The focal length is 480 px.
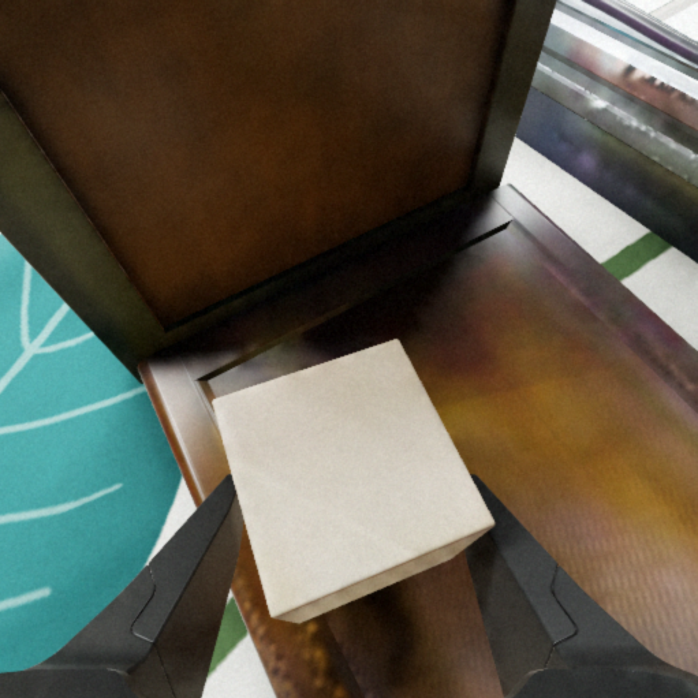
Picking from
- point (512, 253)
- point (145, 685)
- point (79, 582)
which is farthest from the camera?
point (512, 253)

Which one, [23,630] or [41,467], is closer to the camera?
[23,630]

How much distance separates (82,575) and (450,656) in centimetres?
12.8

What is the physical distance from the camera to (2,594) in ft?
0.549

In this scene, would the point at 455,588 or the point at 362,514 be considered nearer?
the point at 362,514

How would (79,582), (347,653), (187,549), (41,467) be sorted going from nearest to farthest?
(187,549)
(347,653)
(79,582)
(41,467)

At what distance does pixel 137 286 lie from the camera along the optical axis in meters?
0.168

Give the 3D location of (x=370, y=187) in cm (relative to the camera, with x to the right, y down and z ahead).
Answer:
(0.9, -6.5, 19.3)

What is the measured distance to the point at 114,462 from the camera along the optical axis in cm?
19.0

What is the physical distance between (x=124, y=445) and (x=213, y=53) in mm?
146

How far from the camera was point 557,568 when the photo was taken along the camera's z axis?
9.8 cm

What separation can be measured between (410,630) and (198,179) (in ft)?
0.505

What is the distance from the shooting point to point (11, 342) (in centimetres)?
21.9

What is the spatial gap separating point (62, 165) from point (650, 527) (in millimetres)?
209

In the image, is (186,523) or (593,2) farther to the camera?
(593,2)

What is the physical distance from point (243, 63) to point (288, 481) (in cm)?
11.0

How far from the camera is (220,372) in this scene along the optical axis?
0.626 feet

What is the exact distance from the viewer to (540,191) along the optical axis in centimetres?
25.9

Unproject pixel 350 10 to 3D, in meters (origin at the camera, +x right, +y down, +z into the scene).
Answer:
(0.000, -0.095, 0.134)

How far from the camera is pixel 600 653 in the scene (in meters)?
0.080

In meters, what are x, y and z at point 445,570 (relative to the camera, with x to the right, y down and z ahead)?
(0.031, 0.072, 0.154)

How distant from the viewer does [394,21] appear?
0.471 feet

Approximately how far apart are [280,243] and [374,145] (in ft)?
0.169
